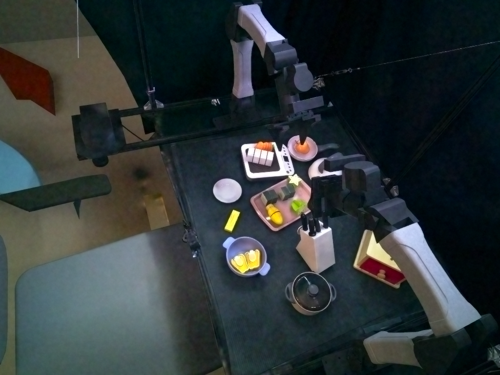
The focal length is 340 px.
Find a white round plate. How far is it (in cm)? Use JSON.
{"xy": [232, 187], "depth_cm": 118.7}
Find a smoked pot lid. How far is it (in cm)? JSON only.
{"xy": [308, 298], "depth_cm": 94.5}
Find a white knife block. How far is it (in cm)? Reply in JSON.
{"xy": [319, 259], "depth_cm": 100.8}
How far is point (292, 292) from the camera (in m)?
0.954
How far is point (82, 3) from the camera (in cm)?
103.0
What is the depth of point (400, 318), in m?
1.010
